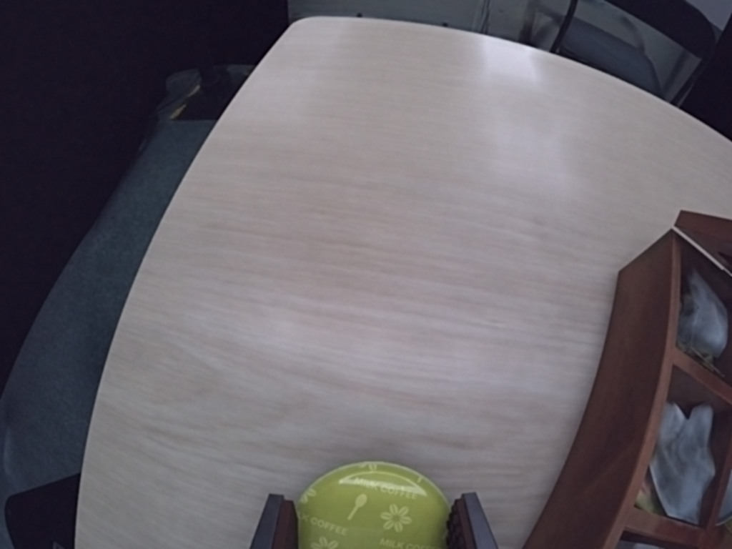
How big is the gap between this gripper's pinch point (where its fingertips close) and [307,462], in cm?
4.5

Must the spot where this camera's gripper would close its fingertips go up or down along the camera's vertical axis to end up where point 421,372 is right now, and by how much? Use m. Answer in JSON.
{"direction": "up", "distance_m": 0.033}

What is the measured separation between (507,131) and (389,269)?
0.14 m

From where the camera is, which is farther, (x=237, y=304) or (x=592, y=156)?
(x=592, y=156)

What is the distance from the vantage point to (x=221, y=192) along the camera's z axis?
0.606ft

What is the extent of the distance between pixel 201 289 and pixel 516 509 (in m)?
0.18

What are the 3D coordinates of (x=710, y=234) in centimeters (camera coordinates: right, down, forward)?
(13.7, -1.6, 8.7)

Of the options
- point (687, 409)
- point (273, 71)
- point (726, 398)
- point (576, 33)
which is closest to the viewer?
point (726, 398)

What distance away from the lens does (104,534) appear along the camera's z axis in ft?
0.33

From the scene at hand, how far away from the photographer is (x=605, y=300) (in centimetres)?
15.6

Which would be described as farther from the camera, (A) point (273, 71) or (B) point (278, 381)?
(A) point (273, 71)

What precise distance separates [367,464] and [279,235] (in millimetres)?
118

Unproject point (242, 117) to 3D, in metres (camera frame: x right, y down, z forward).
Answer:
(-0.087, -0.111, 0.214)

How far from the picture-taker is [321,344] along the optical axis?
0.486 feet

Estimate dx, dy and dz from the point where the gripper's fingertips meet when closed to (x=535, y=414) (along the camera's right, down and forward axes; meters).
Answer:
(0.074, -0.012, 0.044)

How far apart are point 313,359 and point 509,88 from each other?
0.25 m

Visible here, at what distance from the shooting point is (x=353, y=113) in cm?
21.3

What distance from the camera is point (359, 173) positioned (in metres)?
0.19

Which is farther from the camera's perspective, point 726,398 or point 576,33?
point 576,33

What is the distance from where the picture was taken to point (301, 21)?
28.5cm

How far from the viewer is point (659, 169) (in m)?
0.20

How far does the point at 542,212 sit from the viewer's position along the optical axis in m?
0.18

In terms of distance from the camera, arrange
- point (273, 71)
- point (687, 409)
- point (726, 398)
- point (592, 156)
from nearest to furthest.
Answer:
point (726, 398), point (687, 409), point (592, 156), point (273, 71)

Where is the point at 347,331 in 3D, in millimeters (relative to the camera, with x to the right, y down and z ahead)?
(-8, 25, 151)

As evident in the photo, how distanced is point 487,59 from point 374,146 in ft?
0.54

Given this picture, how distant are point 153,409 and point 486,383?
0.15 meters

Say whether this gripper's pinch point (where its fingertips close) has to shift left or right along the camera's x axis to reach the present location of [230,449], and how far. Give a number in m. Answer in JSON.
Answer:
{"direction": "left", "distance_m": 0.061}
